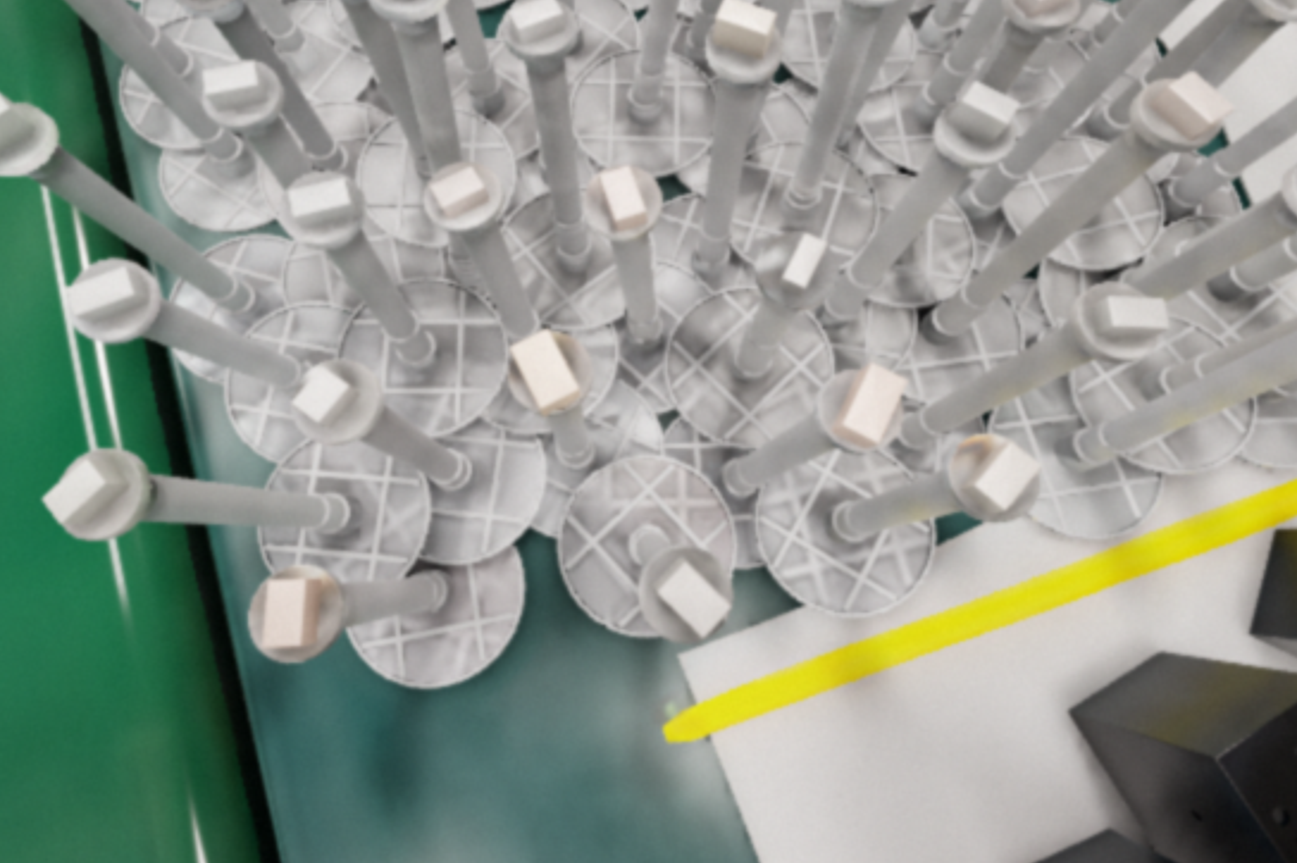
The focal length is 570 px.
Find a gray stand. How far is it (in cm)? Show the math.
Location: (678, 537)
Endpoints: (647, 455), (647, 636)
Size in the image = 636 - 455 = 181 px
True size ≈ 9.6 cm
Distance from the camera = focal length * true size / size in the image = 570 * 9.6 / 181 = 30.2 cm
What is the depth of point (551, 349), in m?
0.180
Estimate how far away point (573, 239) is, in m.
0.313
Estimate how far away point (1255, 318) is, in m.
0.338
